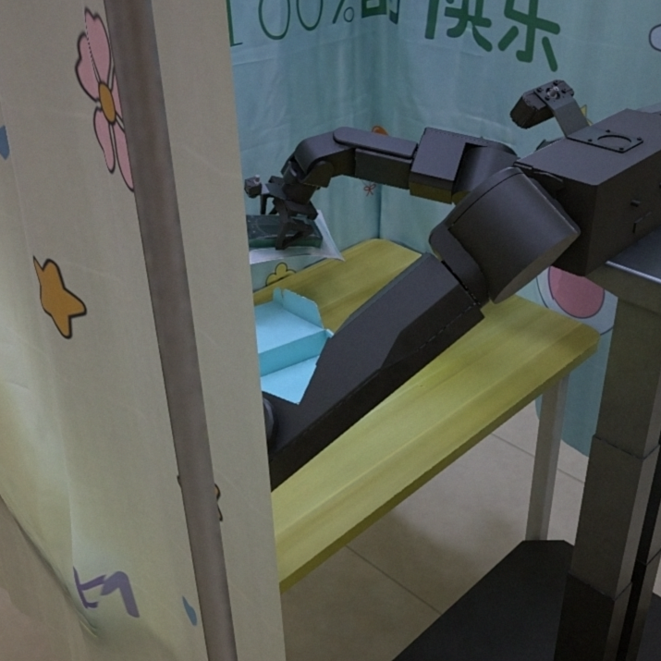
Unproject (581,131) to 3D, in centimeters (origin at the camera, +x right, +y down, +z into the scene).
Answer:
(31.6, -25.0, 110.7)

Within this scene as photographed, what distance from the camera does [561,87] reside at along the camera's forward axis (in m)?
1.128

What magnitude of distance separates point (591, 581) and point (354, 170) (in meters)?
0.794

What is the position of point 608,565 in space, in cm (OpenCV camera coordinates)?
(40.2, 33.9, 127.9)

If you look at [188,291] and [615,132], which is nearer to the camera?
[188,291]

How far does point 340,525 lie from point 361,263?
772mm

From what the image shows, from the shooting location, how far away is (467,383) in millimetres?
1512

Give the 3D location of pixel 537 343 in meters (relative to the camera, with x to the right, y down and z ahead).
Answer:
(0.377, 0.024, 1.609)

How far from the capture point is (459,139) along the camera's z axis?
59.50 inches

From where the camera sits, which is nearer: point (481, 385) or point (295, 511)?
point (295, 511)

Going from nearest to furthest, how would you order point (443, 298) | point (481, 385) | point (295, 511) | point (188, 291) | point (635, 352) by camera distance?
point (188, 291)
point (443, 298)
point (635, 352)
point (295, 511)
point (481, 385)

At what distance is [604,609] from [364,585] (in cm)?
86.0

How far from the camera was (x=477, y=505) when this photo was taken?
2309 millimetres

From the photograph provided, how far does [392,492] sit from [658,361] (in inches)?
16.71

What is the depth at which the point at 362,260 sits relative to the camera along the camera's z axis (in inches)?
74.83

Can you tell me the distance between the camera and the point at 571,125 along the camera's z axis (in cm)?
110.4

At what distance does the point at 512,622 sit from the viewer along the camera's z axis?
1697 millimetres

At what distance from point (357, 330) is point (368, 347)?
2.5 cm

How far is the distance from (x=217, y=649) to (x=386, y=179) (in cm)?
106.2

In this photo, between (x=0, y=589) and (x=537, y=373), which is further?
(x=0, y=589)

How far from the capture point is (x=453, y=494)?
2.346 m

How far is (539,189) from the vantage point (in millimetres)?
1014

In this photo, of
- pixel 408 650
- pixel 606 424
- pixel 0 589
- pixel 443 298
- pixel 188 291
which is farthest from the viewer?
pixel 0 589
